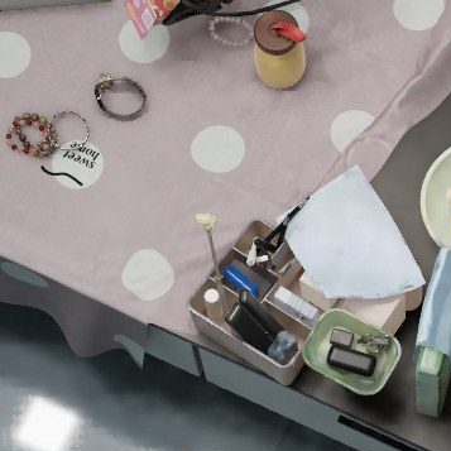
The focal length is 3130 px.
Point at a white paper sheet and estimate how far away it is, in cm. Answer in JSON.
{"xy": [359, 238], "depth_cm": 421.5}
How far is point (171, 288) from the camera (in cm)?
430.3
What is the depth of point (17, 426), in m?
4.695
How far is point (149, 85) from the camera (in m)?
4.393
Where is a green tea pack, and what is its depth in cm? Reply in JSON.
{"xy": [428, 403], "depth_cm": 418.2}
